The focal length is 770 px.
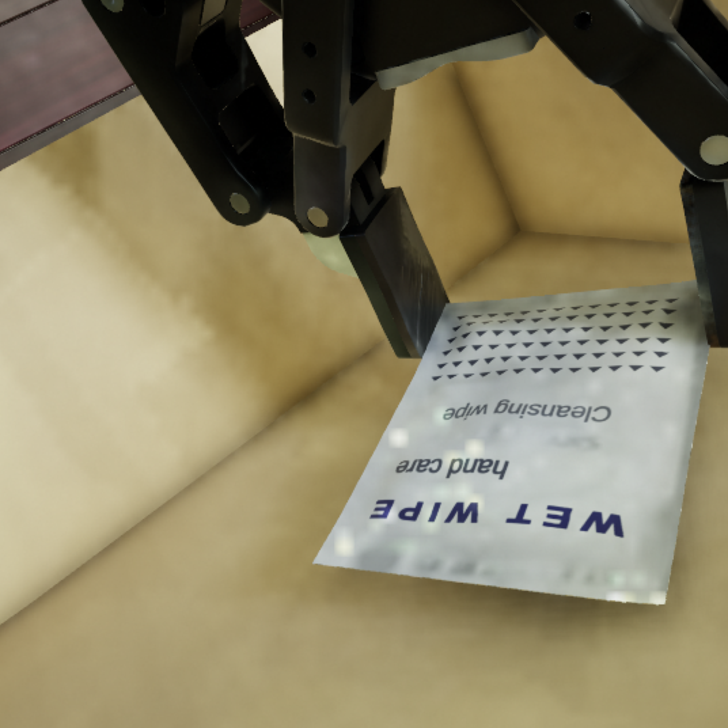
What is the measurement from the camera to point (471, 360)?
178mm

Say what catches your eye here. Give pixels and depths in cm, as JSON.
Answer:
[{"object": "white wet wipe packet", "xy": [557, 484], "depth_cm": 13.8}]

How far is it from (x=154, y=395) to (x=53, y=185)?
2.72 inches

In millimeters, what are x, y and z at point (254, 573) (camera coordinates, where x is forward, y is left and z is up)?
(198, 27, -54)

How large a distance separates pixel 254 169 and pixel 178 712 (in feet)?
0.394

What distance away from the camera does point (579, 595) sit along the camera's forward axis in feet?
0.393

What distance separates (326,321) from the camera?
27.2cm

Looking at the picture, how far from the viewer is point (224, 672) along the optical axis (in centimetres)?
17.2

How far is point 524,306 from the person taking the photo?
185mm

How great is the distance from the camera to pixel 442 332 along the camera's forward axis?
0.192m

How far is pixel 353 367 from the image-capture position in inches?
10.85

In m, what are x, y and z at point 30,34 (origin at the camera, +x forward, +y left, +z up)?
(0.751, 0.316, 0.313)

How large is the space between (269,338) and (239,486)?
5.2cm

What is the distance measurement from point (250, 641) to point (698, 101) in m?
0.142

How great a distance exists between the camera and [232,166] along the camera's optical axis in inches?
6.67
